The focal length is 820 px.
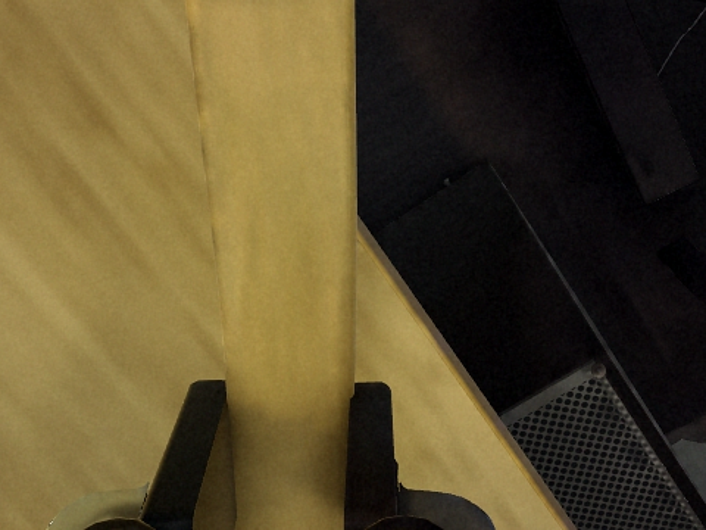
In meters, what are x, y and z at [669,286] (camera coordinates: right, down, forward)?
(0.402, 0.027, 1.032)

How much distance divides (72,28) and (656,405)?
3.481 ft

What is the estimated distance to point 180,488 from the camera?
103mm

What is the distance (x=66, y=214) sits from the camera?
0.18m

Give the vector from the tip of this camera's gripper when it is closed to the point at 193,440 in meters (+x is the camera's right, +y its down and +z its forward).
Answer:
(-0.012, -0.003, -0.022)

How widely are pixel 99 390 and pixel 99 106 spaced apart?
67 millimetres

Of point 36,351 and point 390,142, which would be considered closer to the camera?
point 36,351

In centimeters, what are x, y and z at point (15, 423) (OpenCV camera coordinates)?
(-8.1, 3.8, 19.8)

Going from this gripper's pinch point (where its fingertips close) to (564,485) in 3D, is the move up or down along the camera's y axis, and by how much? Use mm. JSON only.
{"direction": "down", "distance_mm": 113}

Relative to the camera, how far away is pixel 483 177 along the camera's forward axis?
0.92 metres

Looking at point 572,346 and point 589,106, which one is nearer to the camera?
point 572,346

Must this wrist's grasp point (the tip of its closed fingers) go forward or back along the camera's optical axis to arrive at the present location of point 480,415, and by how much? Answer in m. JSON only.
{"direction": "forward", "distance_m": 0.062}

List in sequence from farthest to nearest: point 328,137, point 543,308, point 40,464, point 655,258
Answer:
1. point 655,258
2. point 543,308
3. point 40,464
4. point 328,137

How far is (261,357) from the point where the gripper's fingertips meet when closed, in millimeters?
20

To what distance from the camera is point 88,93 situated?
0.563 feet

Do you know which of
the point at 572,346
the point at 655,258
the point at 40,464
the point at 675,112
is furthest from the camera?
the point at 655,258

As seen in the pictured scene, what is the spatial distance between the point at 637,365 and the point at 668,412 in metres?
0.09

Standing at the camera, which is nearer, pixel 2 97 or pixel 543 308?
pixel 2 97

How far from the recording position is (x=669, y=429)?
110.4cm

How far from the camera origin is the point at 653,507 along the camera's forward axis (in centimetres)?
52.6

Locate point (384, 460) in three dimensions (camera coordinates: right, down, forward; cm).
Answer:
(0.4, 2.6, 10.9)

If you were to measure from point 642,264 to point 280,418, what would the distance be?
97.2 cm

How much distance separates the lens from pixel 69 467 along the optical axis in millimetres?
202

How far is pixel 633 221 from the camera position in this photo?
3.291 ft

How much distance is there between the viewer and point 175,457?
0.11 m

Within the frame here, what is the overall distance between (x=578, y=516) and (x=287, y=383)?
459 mm

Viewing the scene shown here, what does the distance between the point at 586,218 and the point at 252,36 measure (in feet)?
3.11
